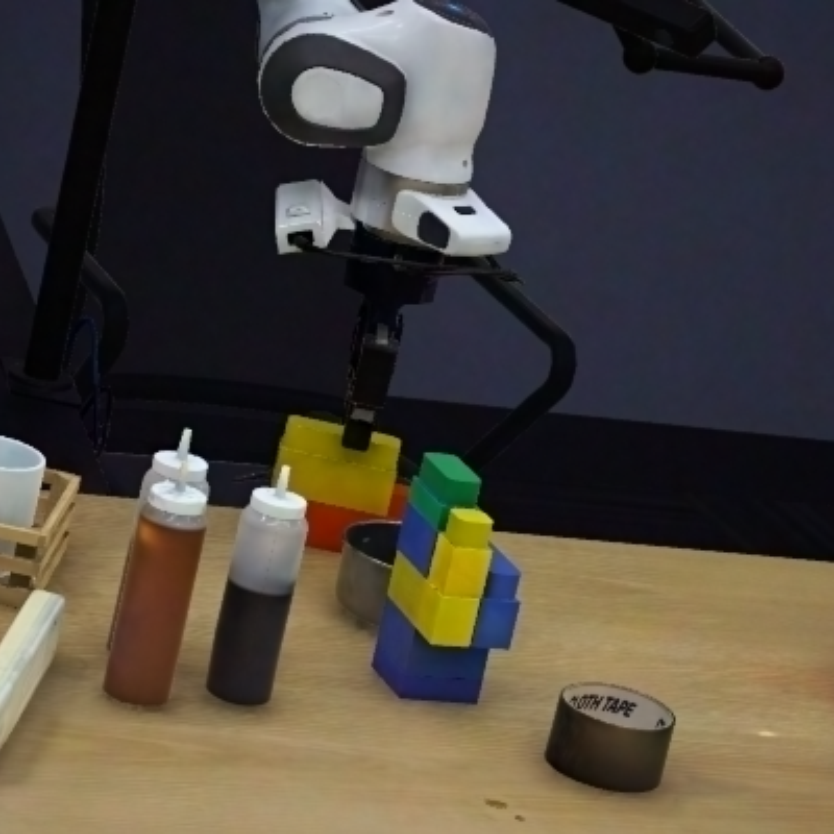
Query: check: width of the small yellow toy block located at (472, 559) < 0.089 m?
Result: Yes
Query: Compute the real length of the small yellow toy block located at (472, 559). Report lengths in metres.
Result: My estimate is 0.06 m.
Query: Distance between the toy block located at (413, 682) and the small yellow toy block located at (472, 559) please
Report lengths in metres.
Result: It's about 0.12 m.
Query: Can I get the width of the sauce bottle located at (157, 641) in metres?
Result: I'd put it at 0.05 m.
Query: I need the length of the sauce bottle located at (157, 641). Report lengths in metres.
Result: It comes to about 0.14 m.
